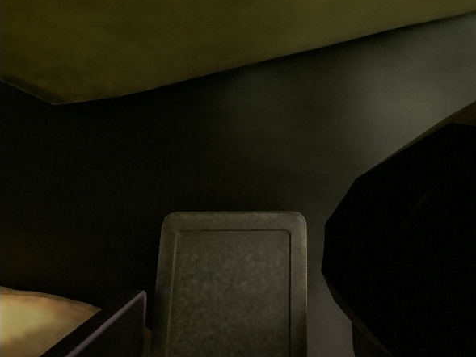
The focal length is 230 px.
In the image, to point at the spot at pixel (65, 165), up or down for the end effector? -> Up
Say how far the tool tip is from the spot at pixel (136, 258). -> ~5.8cm
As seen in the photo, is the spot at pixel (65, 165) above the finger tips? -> Yes
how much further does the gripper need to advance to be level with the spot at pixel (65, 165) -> ~2.7cm
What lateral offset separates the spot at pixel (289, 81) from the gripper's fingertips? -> 2.0cm to the right
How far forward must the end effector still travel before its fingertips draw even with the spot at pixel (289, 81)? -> ~3.5cm
